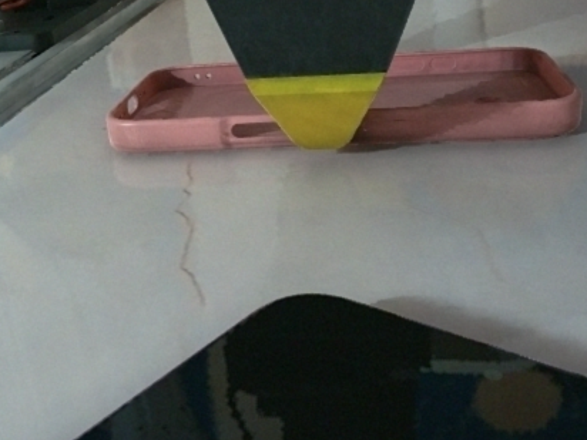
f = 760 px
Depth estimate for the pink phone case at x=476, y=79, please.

28.9 cm

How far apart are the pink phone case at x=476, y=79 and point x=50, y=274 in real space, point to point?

18.0 cm

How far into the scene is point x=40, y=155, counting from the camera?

25.3 cm

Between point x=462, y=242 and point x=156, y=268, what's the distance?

7.0 cm

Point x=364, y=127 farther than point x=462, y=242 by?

5.7 cm

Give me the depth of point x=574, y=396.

11.5 cm

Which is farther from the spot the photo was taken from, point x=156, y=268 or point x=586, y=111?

point x=586, y=111

